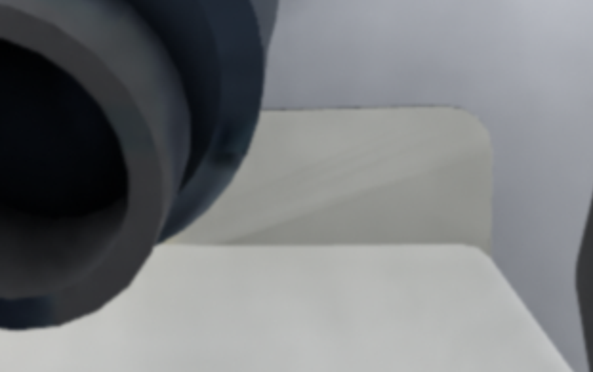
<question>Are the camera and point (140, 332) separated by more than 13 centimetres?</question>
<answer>yes</answer>
